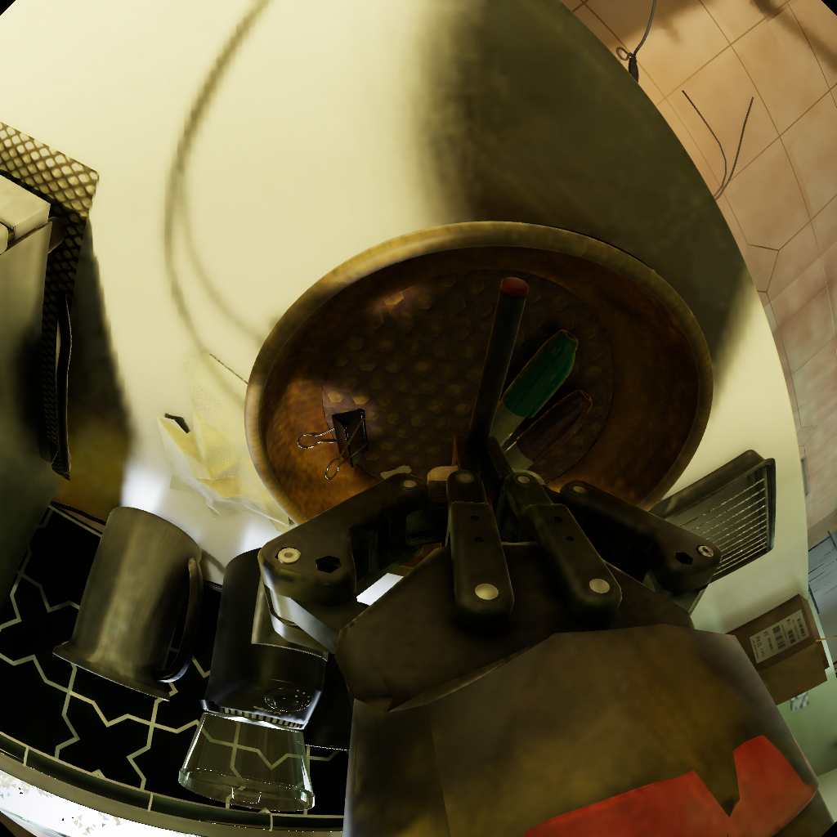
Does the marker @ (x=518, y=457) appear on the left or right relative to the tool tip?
right
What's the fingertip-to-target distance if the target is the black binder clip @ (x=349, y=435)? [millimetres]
about 83 mm
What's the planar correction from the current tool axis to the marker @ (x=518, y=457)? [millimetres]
39 mm to the right / 28 mm down
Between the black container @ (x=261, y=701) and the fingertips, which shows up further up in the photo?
the fingertips
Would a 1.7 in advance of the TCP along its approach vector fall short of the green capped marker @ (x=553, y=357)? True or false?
false
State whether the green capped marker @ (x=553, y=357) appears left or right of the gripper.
right
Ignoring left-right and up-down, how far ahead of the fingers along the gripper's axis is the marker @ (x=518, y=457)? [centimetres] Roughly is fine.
about 6 cm
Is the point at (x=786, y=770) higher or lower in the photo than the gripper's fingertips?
lower
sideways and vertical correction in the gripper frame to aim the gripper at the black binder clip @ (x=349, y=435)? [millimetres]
62 mm to the left / 11 mm down
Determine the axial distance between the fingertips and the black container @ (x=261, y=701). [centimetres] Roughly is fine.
about 2 cm
